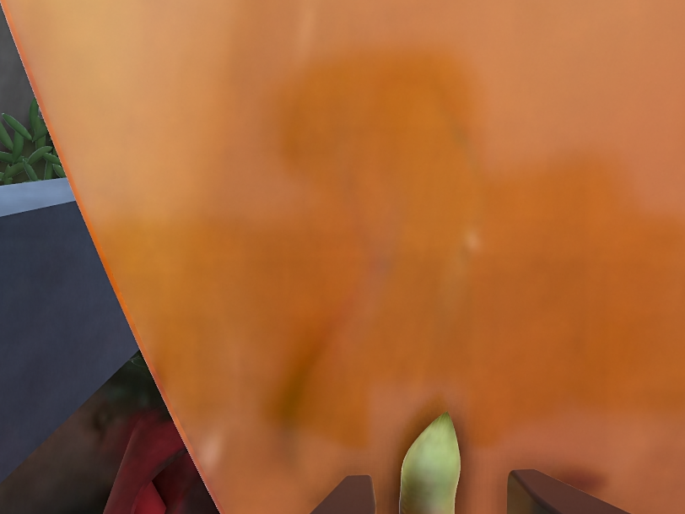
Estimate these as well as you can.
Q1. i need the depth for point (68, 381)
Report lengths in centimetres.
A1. ~46.6 cm

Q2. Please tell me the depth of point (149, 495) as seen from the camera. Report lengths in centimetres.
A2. ~90.5 cm

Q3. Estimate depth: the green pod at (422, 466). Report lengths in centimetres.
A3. ~11.3 cm

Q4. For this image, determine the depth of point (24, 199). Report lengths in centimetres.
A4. ~49.3 cm

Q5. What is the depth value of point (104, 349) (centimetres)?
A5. ~53.0 cm

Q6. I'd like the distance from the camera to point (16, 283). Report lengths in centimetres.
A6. ~39.7 cm

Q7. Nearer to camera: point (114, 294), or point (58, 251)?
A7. Point (58, 251)

